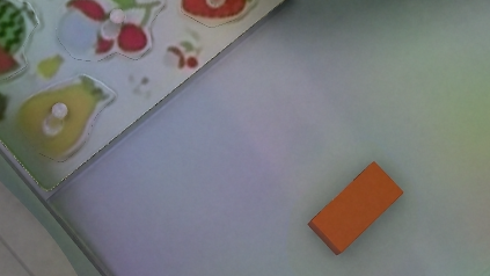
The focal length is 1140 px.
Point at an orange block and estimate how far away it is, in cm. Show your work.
Pixel: (355, 198)
Edge pixels: (322, 240), (388, 176)
Size in pixels = sqrt((388 - 322)**2 + (240 - 176)**2) = 92 px
Real size ~ 6.1 cm
Distance = focal length * real size / size in pixels = 1140 * 6.1 / 92 = 75.6 cm
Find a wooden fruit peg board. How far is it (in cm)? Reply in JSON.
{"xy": [172, 67], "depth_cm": 75.7}
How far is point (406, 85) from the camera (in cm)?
77.8
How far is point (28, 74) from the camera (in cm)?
74.5
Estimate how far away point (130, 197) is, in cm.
73.6
